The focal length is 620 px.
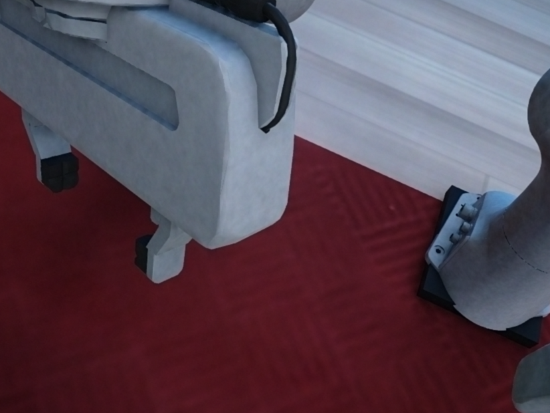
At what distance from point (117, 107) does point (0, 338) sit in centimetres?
59.3

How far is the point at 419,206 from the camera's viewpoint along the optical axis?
0.99 m

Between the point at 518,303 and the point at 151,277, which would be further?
the point at 518,303

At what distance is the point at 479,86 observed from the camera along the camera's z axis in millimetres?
1187

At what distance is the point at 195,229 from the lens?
0.22 metres

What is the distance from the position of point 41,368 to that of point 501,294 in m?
0.59

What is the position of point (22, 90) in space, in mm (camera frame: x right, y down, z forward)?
(-123, -57, 291)

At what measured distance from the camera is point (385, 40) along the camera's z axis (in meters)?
1.20

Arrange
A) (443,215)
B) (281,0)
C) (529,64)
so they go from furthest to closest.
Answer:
(529,64) > (443,215) > (281,0)

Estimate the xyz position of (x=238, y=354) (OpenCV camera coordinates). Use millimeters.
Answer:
(-48, 189, 789)

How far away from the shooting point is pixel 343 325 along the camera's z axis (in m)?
0.85

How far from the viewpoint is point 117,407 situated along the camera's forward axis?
0.72 m

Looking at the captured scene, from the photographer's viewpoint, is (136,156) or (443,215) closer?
(136,156)

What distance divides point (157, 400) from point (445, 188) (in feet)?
1.89

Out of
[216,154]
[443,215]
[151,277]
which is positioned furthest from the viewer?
[443,215]

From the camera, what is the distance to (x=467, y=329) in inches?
35.10

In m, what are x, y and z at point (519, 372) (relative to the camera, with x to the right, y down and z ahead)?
(0.173, 0.118, 0.456)

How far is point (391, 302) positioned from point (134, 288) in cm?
35.9

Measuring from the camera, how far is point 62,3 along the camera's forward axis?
224 millimetres

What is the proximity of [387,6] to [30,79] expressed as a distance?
1.08 meters

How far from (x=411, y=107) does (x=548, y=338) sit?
44.0 centimetres

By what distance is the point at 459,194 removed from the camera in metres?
0.99

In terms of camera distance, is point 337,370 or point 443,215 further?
point 443,215
